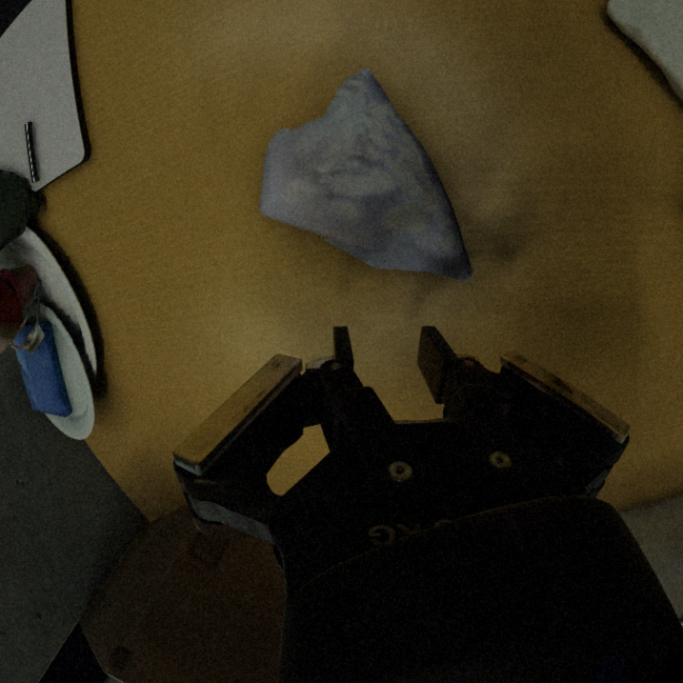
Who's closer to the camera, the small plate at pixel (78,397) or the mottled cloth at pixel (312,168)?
mottled cloth

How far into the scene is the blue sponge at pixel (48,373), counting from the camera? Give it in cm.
28.9

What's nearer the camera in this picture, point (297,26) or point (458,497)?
point (458,497)

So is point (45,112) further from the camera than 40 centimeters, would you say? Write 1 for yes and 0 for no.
0

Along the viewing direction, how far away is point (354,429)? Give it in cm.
8.7

